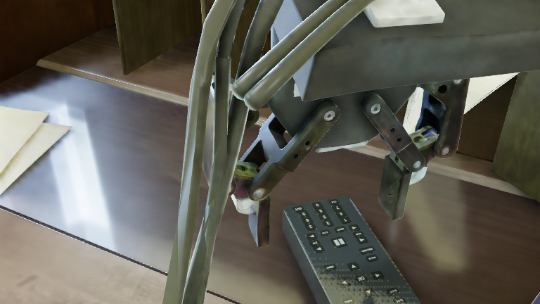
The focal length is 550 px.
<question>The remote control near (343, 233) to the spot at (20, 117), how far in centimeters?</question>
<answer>~37 centimeters</answer>
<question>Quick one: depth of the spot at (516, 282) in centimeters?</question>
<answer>Roughly 40 centimeters from the viewpoint.</answer>
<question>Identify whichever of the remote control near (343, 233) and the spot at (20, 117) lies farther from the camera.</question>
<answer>The spot at (20, 117), I'd say.</answer>
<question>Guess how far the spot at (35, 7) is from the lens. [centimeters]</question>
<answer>The spot at (35, 7) sits about 67 centimeters away.</answer>
